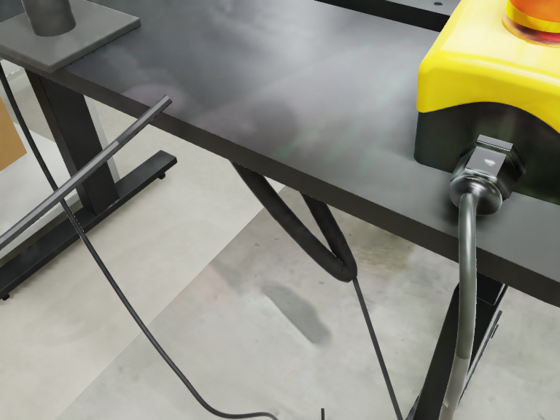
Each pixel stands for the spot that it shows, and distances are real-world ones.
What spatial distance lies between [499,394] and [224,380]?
1.809ft

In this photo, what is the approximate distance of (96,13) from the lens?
0.36 m

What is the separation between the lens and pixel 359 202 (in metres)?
0.24

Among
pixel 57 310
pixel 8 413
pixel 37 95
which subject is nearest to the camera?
pixel 8 413

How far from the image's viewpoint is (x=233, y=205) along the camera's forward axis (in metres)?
1.46

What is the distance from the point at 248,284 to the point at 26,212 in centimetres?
58.9

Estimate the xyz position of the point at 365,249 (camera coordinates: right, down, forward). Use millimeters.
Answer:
(216, 98, 1329)

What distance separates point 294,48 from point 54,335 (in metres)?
1.06

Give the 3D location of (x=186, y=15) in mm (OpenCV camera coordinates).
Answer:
(-66, -137, 370)

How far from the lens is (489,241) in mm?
210

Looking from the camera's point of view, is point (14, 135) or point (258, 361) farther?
point (14, 135)

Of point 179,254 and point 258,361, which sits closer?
point 258,361

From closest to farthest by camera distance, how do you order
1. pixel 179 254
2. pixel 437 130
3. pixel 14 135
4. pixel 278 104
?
pixel 437 130 < pixel 278 104 < pixel 179 254 < pixel 14 135

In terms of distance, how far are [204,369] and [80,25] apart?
88.1 centimetres

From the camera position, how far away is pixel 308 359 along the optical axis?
1.11 meters

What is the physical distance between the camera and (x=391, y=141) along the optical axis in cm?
25.9

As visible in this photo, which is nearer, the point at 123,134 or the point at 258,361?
the point at 123,134

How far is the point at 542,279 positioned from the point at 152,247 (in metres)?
1.24

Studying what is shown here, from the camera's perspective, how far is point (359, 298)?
1.471 feet

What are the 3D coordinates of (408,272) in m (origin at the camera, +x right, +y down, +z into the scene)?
(0.311, 0.151, 1.272)

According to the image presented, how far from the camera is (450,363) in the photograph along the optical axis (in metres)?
0.75

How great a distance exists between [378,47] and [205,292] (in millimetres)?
998

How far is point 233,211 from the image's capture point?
1443 millimetres
